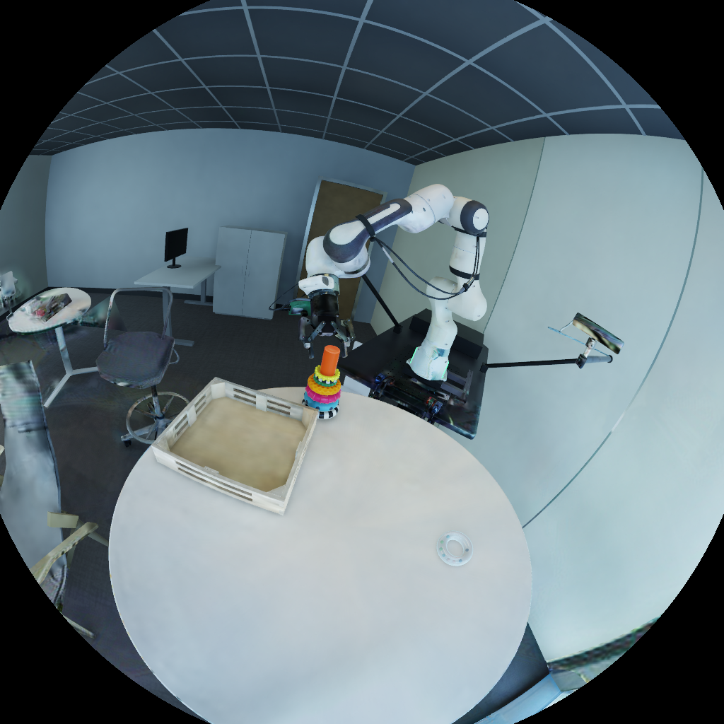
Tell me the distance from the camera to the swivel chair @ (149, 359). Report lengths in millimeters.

I'd estimate 1155 millimeters.

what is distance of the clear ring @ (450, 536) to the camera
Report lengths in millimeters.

The depth is 455 millimeters.

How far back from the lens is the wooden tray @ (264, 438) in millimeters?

It's roughly 596 millimeters from the lens.

